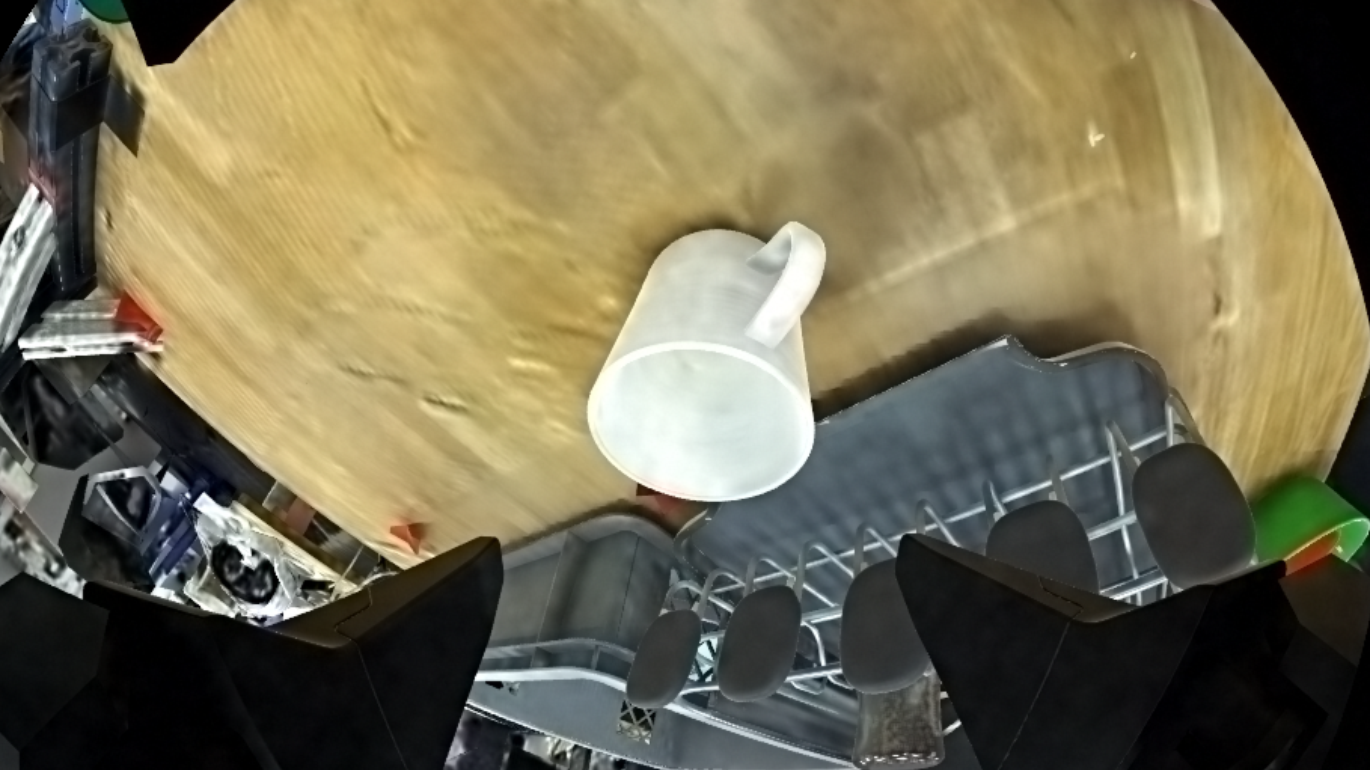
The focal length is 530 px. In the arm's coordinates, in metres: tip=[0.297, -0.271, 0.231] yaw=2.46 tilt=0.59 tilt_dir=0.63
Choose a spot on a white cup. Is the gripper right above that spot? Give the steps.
White cup: pixel (694, 327)
Where the gripper would land: (745, 245)
Error right in the picture ≈ -0.013 m
Error up in the picture ≈ 0.009 m (measured parallel to the ground, though from here the point appears below the landing spot)
Picture right, in the arm's axes = (cos(yaw), sin(yaw)) = (cos(2.46), sin(2.46)) = (-0.777, 0.630)
Picture up, in the arm's axes = (-sin(yaw), cos(yaw)) = (-0.630, -0.777)
Move = error right × picture right + error up × picture up = -0.013 × (-0.777, 0.630) + 0.009 × (-0.630, -0.777) = (0.004, -0.015) m
New position = tip + move = (0.297, -0.271) + (0.004, -0.015) = (0.301, -0.286) m
Distance to move = √(0.004² + (-0.015)²) = 0.016 m
Lined up (within 0.02 m)? 0.016 < 0.02, so yes
